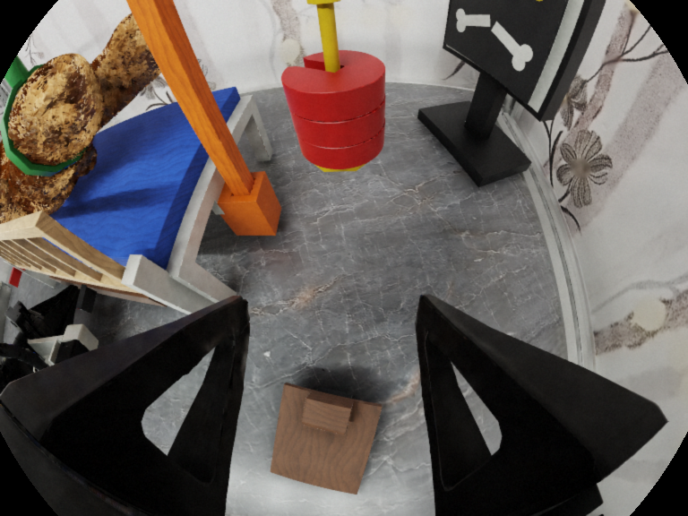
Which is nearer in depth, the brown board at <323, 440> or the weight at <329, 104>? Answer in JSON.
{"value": "weight"}
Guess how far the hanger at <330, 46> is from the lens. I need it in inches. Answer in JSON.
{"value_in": 3.1}
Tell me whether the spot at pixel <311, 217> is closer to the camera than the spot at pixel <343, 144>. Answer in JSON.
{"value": false}
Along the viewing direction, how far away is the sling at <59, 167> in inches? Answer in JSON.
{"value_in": 3.6}
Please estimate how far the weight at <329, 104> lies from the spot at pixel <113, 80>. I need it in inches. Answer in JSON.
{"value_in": 7.2}
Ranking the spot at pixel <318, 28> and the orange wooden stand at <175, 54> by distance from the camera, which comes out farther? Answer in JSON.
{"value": "spot at pixel <318, 28>"}
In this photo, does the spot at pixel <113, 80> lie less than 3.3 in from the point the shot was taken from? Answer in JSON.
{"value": false}
